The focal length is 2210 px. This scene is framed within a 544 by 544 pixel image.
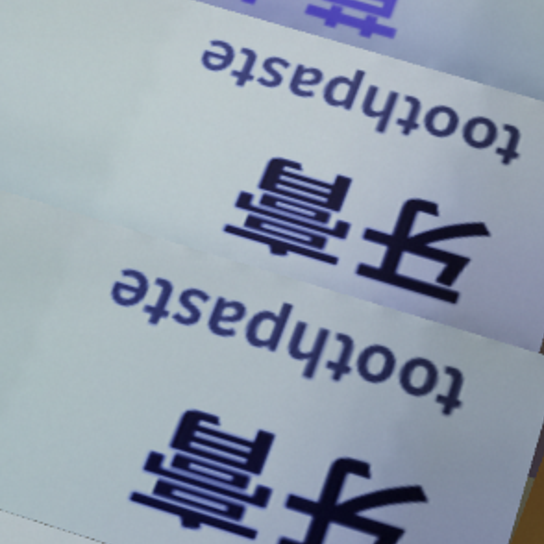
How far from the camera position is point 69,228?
12.14 inches

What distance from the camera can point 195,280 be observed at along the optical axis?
1.002 ft

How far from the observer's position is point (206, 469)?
28.7 centimetres

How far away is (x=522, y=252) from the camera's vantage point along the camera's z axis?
319 millimetres

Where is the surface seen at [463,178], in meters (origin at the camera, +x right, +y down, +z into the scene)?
(0.028, -0.014, 0.326)

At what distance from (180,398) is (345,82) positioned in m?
0.066

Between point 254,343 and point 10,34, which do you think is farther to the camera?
point 10,34

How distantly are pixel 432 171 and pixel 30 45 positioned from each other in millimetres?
64

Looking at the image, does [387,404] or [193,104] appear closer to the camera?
[387,404]

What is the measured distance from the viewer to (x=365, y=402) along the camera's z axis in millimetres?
296

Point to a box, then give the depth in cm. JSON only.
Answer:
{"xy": [0, 322], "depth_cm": 29.7}

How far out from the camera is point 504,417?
0.974 feet

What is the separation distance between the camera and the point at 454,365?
0.988 ft

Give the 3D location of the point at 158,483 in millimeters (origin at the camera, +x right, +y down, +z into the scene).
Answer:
(-15, 27, 285)

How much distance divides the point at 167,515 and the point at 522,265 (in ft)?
0.225

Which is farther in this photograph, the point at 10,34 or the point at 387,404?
the point at 10,34

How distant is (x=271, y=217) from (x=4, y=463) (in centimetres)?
5.8

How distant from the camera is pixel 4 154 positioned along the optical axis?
0.320 meters
